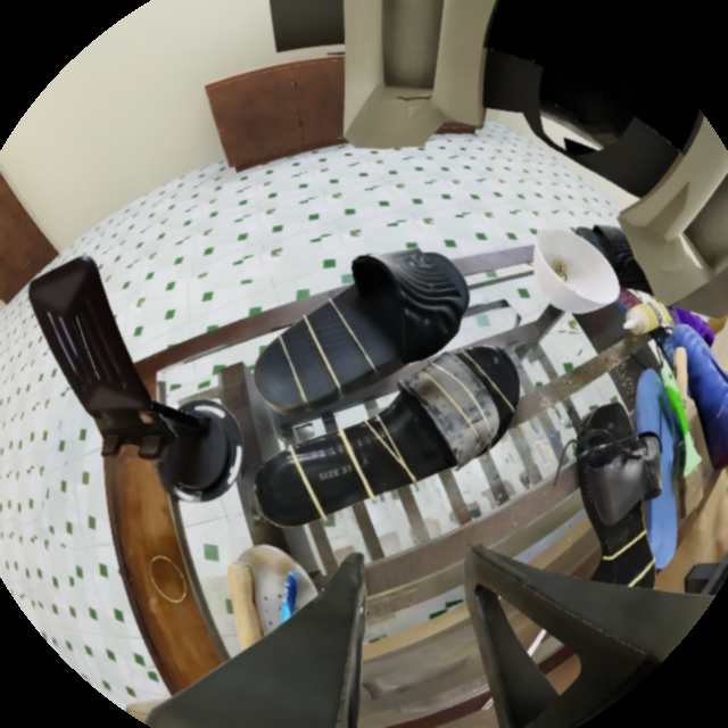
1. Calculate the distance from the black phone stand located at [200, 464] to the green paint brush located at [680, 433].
About 0.528 metres apart.
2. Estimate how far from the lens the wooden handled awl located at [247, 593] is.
Estimated at 0.157 metres.
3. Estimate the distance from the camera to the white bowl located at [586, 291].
It's roughly 0.284 metres from the lens.
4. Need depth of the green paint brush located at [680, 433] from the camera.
It's 0.194 metres away.
